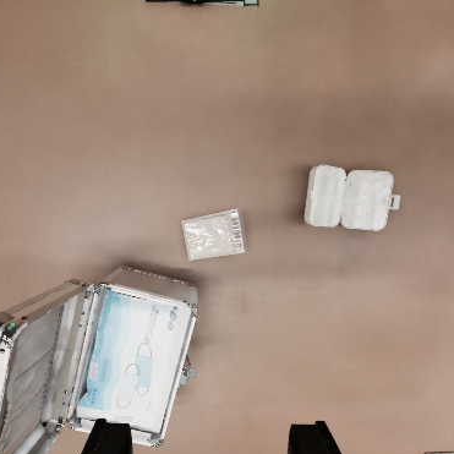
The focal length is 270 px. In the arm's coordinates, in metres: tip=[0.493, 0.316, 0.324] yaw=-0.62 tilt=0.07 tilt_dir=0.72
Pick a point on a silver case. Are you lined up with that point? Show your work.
Silver case: at (44, 364)
Spot straight below the gripper: (198, 257)
Gap right in the picture ≈ -0.220 m
Gap up in the picture ≈ -0.124 m
Picture right, in the arm's axes = (cos(yaw), sin(yaw)) = (cos(-0.62), sin(-0.62)) = (0.814, -0.581)
Picture up, in the arm's axes = (-sin(yaw), cos(yaw)) = (0.581, 0.814)
Move = gap right * picture right + gap up * picture up = -0.220 * (0.814, -0.581) + (-0.124) * (0.581, 0.814) = (-0.251, 0.027) m
Goal = tip + move = (0.493, 0.316) + (-0.251, 0.027) = (0.242, 0.343) m
Distance to move = sqrt((-0.251)^2 + 0.027^2) = 0.252 m
Lined up (within 0.02 m)? 0.252 >= 0.02, so no
